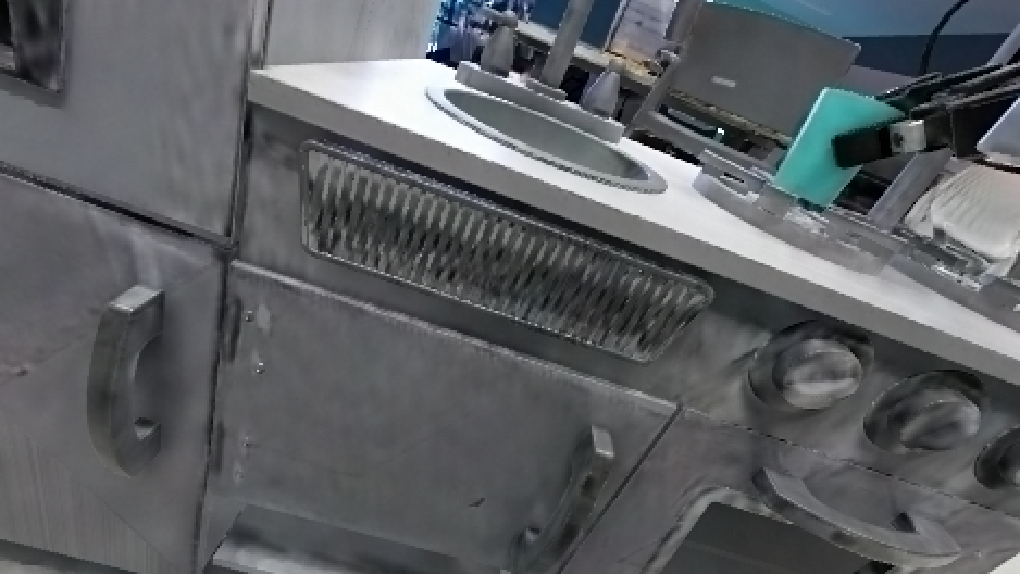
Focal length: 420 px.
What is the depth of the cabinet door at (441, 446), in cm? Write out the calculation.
True span ≈ 22.1 cm
Edges: (217, 374), (608, 501)
Apparent span = √((608 - 217)² + (501 - 374)²) = 411 px
Depth = focal length × true span / apparent span = 420 × 22.1 / 411 = 22.6 cm
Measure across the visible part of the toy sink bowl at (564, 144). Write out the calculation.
True span ≈ 15.1 cm
Edges: (424, 91), (667, 188)
Apparent span = √((667 - 424)² + (188 - 91)²) = 262 px
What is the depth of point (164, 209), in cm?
19.0
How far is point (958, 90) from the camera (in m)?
0.242
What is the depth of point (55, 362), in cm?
23.0
